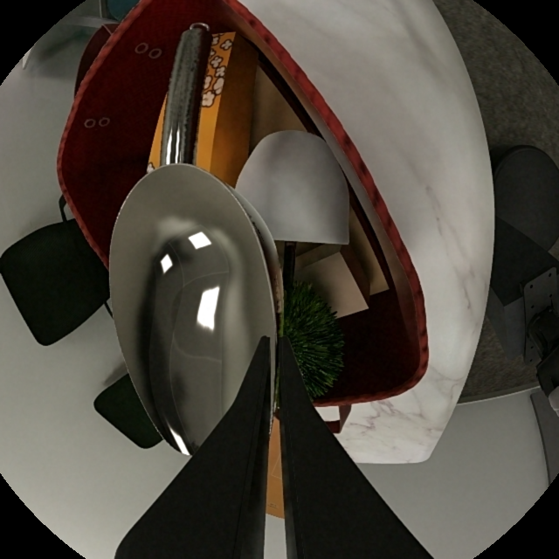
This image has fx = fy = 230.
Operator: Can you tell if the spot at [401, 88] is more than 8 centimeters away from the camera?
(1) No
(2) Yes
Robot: 2
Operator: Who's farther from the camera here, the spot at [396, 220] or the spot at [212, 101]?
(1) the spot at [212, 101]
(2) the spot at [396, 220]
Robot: 2
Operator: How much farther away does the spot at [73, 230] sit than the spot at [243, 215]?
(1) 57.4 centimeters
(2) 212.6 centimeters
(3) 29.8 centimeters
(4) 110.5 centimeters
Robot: 1
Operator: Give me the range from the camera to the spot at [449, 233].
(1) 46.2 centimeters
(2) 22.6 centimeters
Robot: 2
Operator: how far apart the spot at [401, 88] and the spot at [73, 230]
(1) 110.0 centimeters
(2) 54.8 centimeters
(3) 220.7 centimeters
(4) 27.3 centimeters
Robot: 1
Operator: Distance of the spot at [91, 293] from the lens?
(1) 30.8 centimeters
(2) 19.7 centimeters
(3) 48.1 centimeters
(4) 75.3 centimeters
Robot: 4
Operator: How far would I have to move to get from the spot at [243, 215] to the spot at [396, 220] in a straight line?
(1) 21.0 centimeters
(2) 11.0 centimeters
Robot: 1
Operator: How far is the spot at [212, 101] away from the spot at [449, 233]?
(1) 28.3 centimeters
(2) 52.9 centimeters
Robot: 1
